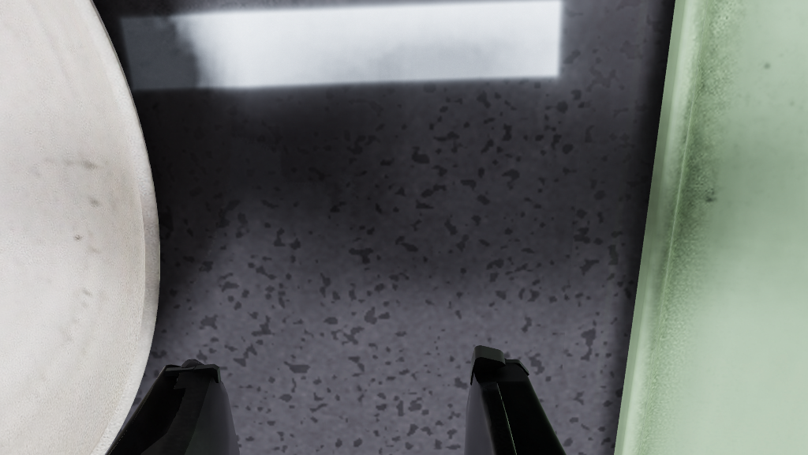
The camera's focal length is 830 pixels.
How far sideways must you move the gripper to be aligned with point x=739, y=216 in centimetres? Use signs: + is right. -> +7.7
With a tolerance of 4 centimetres, is the gripper pointed at point x=20, y=224? Reply YES or NO. -> NO
what sideways move puts the gripper in line with point x=35, y=367 in centimetres? Positive means right. -> -7.2
How far away from the viewer does point x=35, y=367 sit in centimetres? -> 18.2
